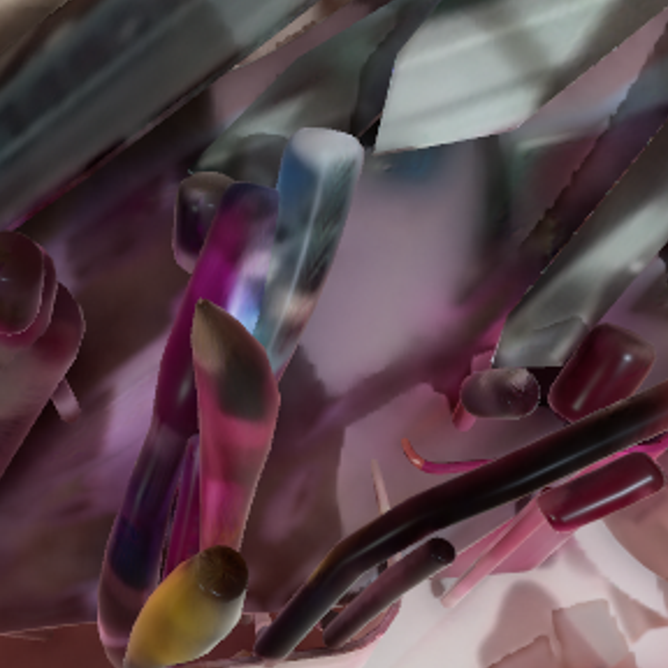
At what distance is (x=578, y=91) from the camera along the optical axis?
185 mm

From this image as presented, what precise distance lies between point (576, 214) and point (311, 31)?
0.072 m

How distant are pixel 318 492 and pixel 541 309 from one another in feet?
0.207

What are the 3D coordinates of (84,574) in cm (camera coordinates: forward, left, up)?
(16.5, 5.8, -5.6)

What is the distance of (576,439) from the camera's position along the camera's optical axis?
126mm

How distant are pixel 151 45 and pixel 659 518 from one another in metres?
0.202

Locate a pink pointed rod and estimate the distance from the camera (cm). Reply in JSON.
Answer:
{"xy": [226, 344], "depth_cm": 9.1}

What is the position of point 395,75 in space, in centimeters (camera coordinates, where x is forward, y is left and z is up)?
(14.8, -1.0, 4.7)

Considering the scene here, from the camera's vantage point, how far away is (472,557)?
24.1 cm

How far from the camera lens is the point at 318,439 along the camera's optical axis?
7.02 inches

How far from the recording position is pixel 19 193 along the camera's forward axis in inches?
5.93

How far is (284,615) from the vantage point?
14.5 cm

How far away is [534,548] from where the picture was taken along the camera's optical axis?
9.44 inches

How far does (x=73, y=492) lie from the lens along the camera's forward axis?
168 mm
